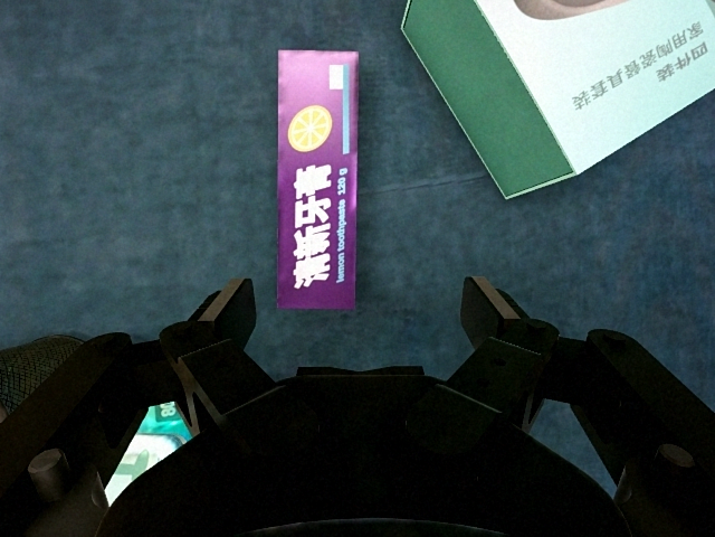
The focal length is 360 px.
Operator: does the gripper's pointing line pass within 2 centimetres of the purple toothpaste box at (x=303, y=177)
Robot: Nope.
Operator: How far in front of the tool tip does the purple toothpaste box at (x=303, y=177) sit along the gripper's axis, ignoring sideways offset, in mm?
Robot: 125
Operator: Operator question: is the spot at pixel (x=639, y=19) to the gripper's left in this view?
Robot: Nope.
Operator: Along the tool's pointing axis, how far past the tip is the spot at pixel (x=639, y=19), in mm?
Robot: 98
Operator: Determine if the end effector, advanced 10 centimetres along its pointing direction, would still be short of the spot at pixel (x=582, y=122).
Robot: Nope.
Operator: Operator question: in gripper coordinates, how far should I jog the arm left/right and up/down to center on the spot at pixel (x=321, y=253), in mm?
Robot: 26 left, then 19 down
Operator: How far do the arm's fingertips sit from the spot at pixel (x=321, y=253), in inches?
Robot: 4.4
